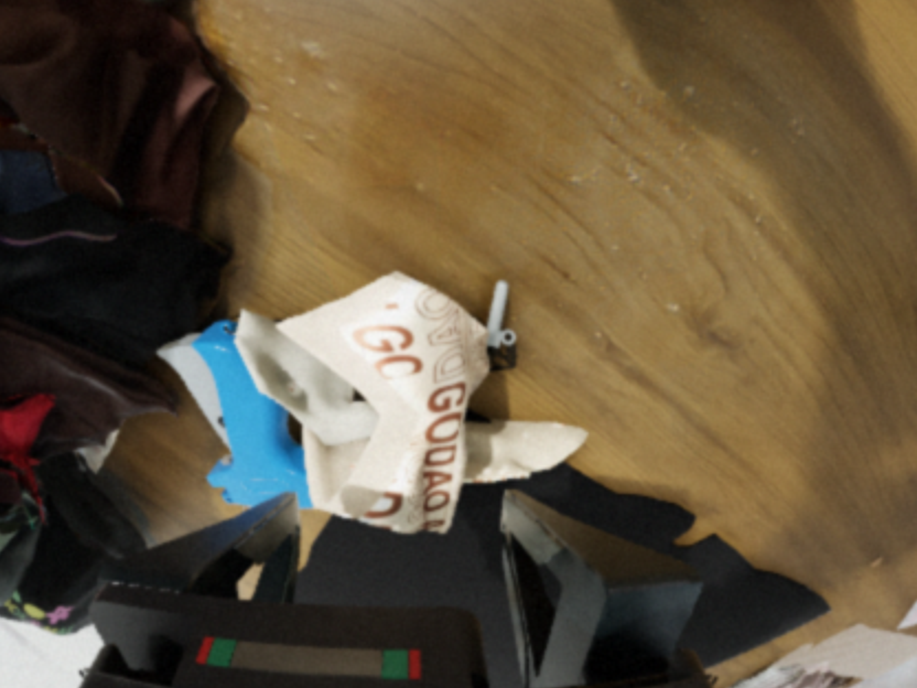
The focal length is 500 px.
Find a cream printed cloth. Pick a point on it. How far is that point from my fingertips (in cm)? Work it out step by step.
Where the fingertips would meet: at (402, 514), depth ≈ 15.7 cm
Cream printed cloth: at (380, 442), depth ≈ 18.3 cm
Ahead = object depth - fingertip depth = 18.3 - 15.7 = 2.6 cm
Right of the fingertips ≈ -0.9 cm
Down from the fingertips ≈ -2.1 cm
Total distance = sqrt(ahead^2 + right^2 + down^2) = sqrt(2.6^2 + (-0.9)^2 + (-2.1)^2) = 3.5 cm
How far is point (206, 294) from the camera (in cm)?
23.0
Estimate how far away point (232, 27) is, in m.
0.156
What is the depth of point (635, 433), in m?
0.227
